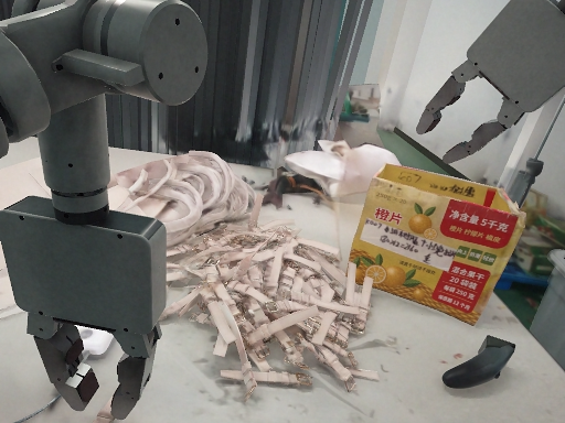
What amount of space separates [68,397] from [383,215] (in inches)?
25.93

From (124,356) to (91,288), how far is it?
0.107 meters

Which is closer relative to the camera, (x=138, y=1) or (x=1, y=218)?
(x=138, y=1)

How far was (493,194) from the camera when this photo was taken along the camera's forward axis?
0.896 metres

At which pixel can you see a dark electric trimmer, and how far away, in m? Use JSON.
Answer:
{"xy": [489, 353], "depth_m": 0.667}

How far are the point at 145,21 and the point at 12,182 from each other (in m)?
0.977

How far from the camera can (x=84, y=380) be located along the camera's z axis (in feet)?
1.511

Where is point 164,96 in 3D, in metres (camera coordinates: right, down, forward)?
(-0.079, -0.077, 0.241)

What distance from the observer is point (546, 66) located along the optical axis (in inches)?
21.81

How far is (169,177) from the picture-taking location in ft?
3.125

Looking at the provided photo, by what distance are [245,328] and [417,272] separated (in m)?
0.425

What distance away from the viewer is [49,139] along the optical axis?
0.294 meters

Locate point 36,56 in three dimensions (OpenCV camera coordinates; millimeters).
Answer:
(-146, -92, 214)

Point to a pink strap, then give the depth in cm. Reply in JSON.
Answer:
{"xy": [273, 327], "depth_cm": 63.4}

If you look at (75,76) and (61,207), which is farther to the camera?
(61,207)

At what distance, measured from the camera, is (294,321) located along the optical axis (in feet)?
2.147

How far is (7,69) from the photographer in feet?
0.603

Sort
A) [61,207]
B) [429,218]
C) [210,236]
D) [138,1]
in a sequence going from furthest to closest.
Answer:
[210,236] > [429,218] > [61,207] > [138,1]

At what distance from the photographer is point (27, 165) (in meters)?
1.013
